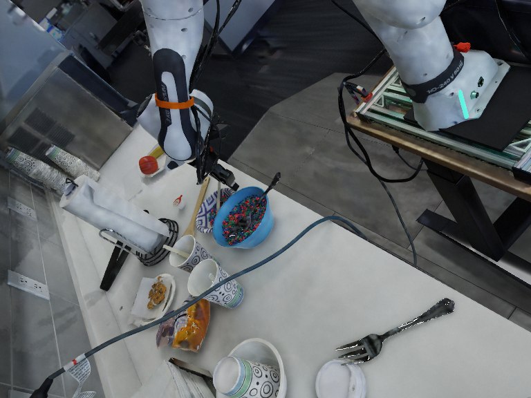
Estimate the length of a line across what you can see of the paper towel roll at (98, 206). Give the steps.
Physical size: about 29.8 cm
Opposite edges: (67, 187), (158, 243)
Size in the image = sqrt((158 - 67)^2 + (243 - 187)^2) = 107 px
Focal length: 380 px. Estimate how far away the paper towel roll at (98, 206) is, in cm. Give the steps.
Distance = focal length * physical size / size in the image = 380 * 29.8 / 107 = 105.8 cm
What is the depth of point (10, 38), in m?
2.014
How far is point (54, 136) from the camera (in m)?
1.825
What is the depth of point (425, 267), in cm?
157.7
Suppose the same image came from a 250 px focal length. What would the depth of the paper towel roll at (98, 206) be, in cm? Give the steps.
Distance = focal length * physical size / size in the image = 250 * 29.8 / 107 = 69.6 cm
